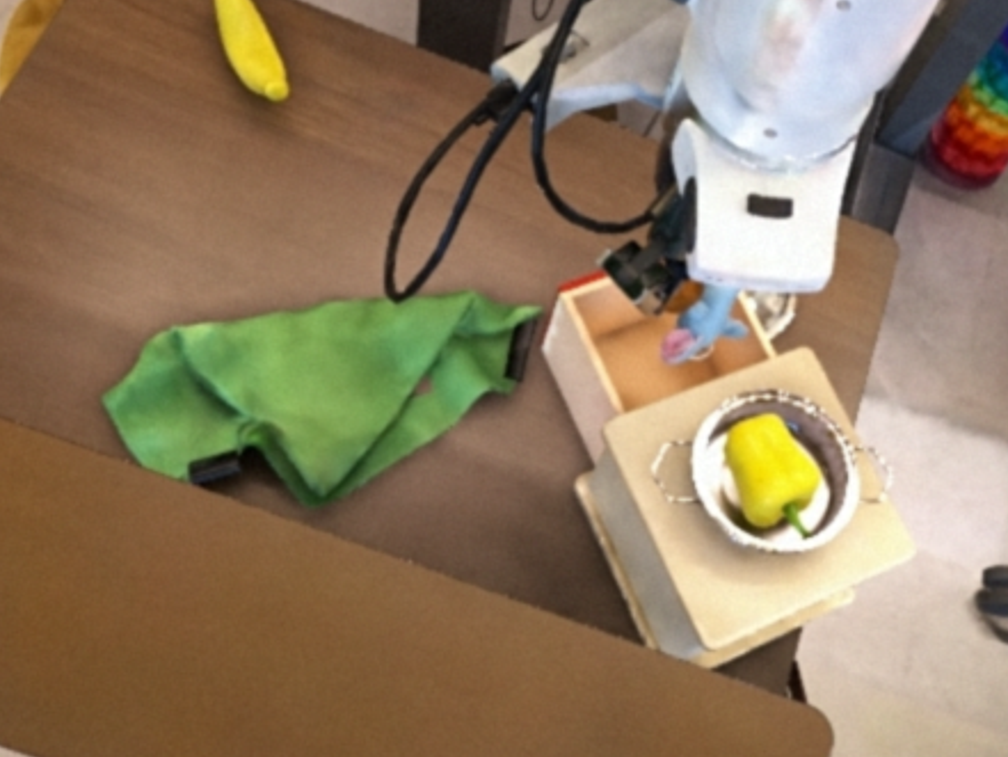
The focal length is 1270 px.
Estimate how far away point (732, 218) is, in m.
0.551
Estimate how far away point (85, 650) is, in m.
0.625
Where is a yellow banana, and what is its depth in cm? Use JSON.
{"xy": [250, 67], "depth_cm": 87.7}
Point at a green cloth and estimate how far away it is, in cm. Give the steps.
Pixel: (355, 415)
Edge pixels: (121, 437), (525, 371)
Span in the image = √((525 − 121)² + (437 − 371)²) = 409 px
True span ≈ 25.6 cm
Distance = focal length × true span ÷ span in the image = 1270 × 25.6 ÷ 409 = 79.5 cm
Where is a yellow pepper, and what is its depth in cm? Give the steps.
Pixel: (762, 476)
Edge pixels: (754, 418), (794, 528)
Span in the image = √((794 − 754)² + (528 − 418)²) = 117 px
True span ≈ 6.7 cm
Distance = focal length × true span ÷ span in the image = 1270 × 6.7 ÷ 117 = 72.7 cm
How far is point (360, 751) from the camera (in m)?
0.638
